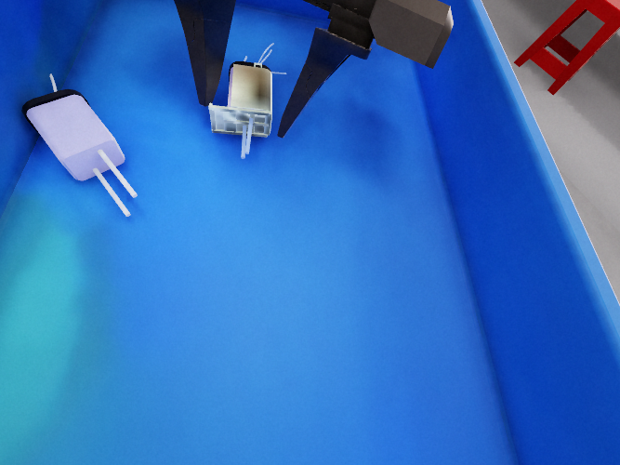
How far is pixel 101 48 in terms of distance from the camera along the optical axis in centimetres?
22.7

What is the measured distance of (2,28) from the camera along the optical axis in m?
0.155

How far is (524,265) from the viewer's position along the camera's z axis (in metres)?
0.159

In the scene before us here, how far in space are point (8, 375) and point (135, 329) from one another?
1.86 inches

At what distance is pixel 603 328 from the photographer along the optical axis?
120 millimetres

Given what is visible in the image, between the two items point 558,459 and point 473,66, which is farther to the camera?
point 473,66

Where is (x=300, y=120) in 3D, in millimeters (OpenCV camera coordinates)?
(-5, -87, 234)

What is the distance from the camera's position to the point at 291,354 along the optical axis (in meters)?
0.174

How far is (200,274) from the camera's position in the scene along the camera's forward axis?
7.14 inches

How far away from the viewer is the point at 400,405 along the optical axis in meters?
0.174

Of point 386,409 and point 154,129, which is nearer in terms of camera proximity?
point 386,409

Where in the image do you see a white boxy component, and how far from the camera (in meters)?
(246,81), 0.204 meters

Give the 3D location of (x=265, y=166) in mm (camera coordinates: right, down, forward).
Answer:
(-28, -46, 214)

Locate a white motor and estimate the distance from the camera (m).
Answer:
(84,148), 0.172 m

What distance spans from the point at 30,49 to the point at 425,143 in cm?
25.8

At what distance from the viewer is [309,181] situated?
0.215 m

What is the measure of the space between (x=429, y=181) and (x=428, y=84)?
9.4 cm
